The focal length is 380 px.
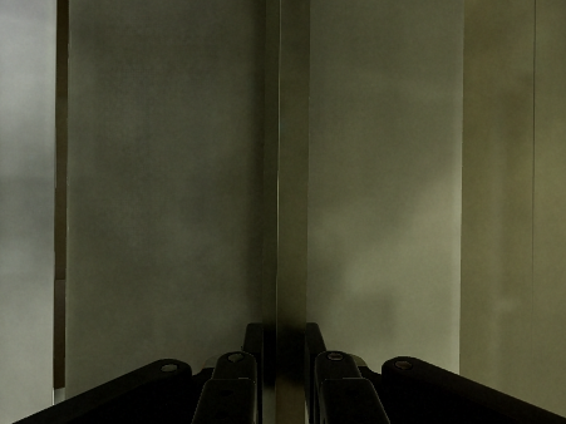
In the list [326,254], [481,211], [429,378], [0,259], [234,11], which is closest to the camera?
[429,378]

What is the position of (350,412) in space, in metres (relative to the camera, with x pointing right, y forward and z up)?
(0.013, 0.077, -0.040)

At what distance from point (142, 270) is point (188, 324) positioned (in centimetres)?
2.9

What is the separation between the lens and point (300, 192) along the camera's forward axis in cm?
14.2

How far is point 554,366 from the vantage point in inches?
23.04

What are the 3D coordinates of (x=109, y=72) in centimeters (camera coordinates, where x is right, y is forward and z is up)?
(-6.3, 13.7, 5.1)

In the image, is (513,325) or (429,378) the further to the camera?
(513,325)

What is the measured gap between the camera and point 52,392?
0.371 meters

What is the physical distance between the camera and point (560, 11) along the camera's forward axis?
0.564 m

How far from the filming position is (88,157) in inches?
5.29

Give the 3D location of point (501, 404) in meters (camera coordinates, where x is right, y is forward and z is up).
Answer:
(0.049, 0.088, -0.043)

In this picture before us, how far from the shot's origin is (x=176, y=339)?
0.501ft

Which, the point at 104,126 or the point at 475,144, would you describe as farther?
the point at 475,144

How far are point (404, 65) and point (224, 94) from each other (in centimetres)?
11.0

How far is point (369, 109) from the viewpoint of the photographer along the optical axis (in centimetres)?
19.8

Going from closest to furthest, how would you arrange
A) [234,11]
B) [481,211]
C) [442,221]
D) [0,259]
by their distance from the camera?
[234,11] → [442,221] → [0,259] → [481,211]

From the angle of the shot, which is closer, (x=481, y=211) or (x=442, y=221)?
(x=442, y=221)

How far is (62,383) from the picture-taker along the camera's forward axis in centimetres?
40.5

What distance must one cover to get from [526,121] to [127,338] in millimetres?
675

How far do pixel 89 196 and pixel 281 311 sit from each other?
0.081m

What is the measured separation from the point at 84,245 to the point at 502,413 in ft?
0.434

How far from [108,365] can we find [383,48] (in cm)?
19.5

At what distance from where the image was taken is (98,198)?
0.137m
